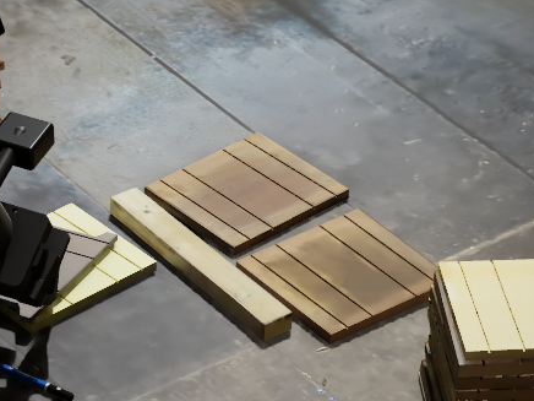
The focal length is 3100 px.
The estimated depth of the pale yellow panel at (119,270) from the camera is two hundred sixty-two centimetres.
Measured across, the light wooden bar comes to three centimetres.
